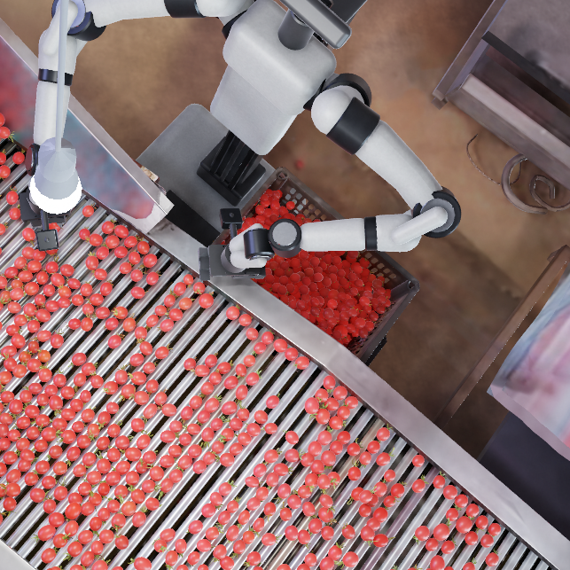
the grey steel rail located at x=333, y=352 distance to camera - 1.88 meters
proximity winner the point at x=534, y=189 vs the point at x=201, y=384 - the point at x=201, y=384
the point at x=156, y=168 depth (from camera) - 2.63 meters
more distant of the point at x=489, y=490 / the point at x=378, y=166 - the point at x=489, y=490
